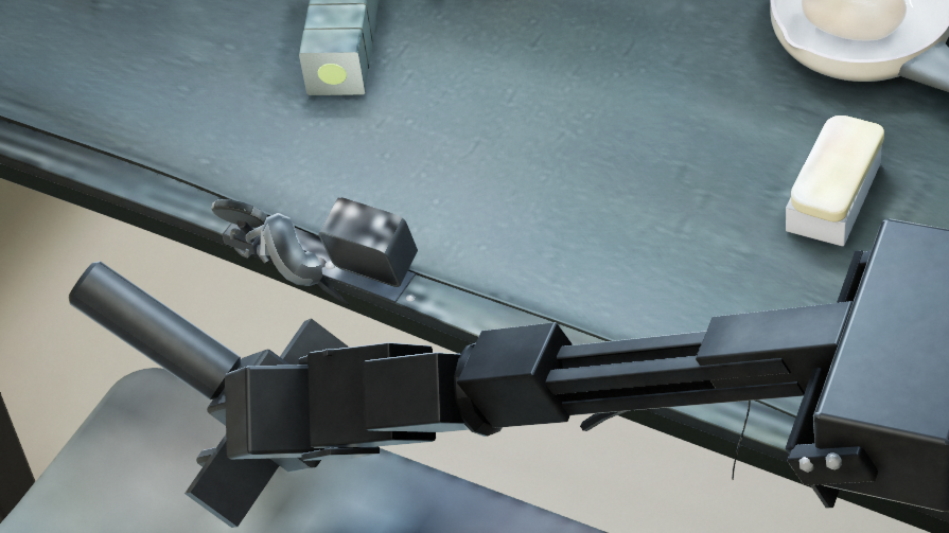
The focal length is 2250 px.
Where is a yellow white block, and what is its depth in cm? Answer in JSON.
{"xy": [828, 179], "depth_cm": 131.4}
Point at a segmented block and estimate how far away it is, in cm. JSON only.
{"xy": [338, 56], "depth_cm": 141.2}
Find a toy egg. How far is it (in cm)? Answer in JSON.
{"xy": [860, 2], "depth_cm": 140.5}
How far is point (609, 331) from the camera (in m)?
1.29
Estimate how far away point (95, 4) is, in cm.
151.2
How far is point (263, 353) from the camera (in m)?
1.00
